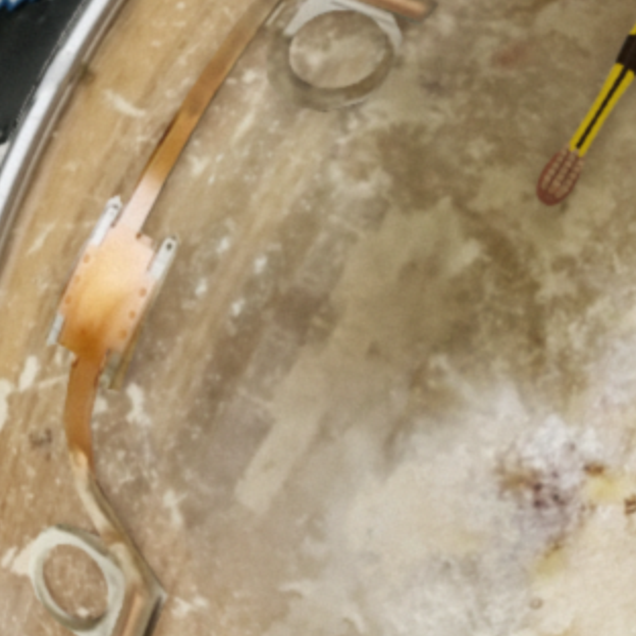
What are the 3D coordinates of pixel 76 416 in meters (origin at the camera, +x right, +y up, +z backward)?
(-0.088, -0.032, -0.194)

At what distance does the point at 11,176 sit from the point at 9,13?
83 millimetres

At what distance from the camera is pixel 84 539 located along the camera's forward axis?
193 mm

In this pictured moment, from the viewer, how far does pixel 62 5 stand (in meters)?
0.202

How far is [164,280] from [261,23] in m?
0.098

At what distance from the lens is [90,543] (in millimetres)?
192

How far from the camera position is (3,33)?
20.7 cm

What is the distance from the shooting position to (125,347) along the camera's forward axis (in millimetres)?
192

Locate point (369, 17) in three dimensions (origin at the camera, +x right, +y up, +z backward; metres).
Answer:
(0.014, 0.108, -0.187)

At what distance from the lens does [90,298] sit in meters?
0.195

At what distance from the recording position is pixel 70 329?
196mm

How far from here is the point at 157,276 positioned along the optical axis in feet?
0.628
